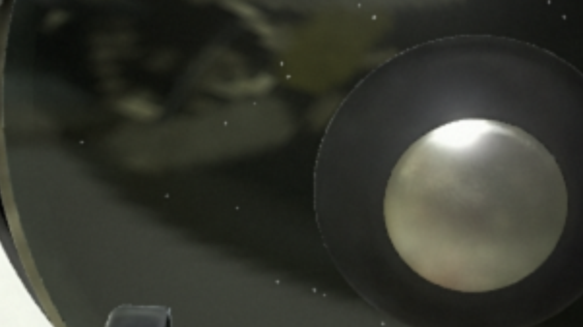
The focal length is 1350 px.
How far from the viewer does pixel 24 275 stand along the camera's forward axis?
28.4 cm

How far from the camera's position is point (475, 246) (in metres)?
0.220

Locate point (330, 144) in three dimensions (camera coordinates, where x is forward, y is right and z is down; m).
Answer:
(0.227, 0.007, -0.003)

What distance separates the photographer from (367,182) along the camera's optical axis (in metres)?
0.223

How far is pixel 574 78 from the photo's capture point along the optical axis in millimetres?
222

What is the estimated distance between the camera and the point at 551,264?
22.4 cm

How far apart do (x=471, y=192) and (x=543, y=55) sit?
26 mm

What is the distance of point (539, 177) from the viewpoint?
0.218 metres

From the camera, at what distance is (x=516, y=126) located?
218mm

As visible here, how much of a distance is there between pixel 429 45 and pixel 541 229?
0.035 metres

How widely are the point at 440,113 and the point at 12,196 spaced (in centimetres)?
10.1

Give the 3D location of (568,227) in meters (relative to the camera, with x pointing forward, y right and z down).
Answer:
(0.222, 0.045, 0.010)

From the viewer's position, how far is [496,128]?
217 millimetres

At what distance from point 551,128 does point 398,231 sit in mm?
30

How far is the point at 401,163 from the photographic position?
0.220m

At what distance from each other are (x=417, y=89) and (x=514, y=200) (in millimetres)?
24

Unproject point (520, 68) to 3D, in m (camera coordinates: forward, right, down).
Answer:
(0.220, 0.037, -0.015)
